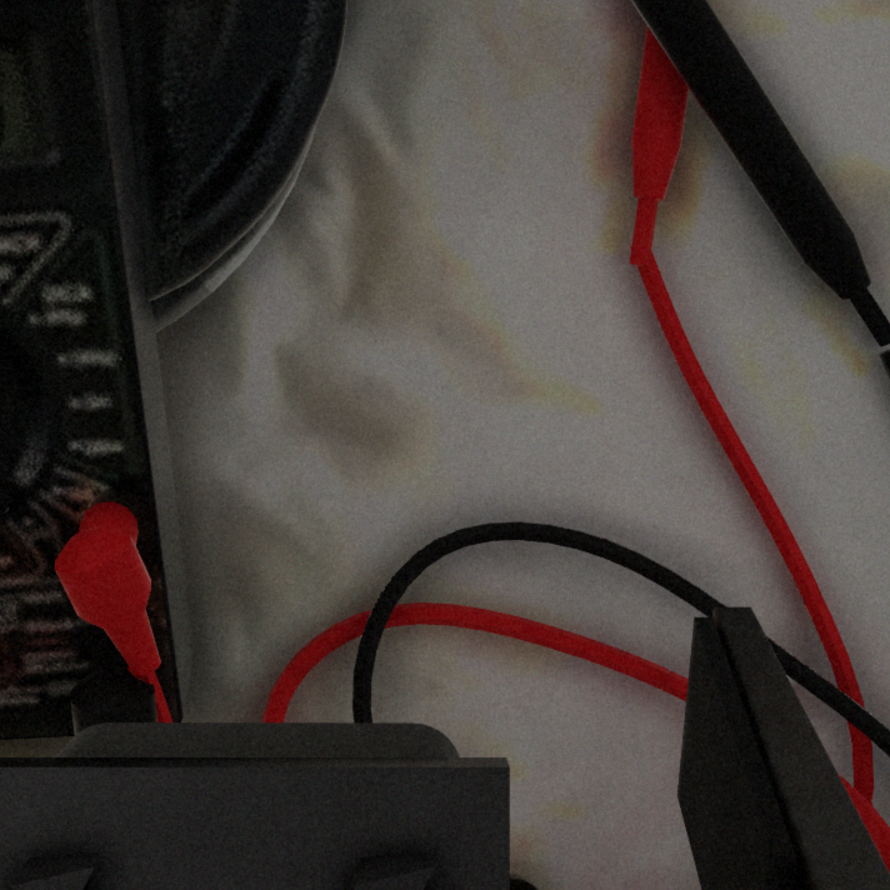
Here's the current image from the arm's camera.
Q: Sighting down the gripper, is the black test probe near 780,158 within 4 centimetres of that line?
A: no
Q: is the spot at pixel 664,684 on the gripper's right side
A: yes
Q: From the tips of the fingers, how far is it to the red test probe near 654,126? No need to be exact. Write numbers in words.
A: fourteen centimetres
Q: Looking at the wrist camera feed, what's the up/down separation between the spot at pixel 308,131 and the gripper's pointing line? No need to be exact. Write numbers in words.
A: up: four centimetres
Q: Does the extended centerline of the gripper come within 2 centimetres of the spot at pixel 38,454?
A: no
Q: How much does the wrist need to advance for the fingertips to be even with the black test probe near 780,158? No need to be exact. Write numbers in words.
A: eleven centimetres
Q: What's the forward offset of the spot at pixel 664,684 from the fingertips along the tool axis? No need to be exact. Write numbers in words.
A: eight centimetres
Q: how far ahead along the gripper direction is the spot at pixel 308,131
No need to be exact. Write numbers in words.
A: nine centimetres
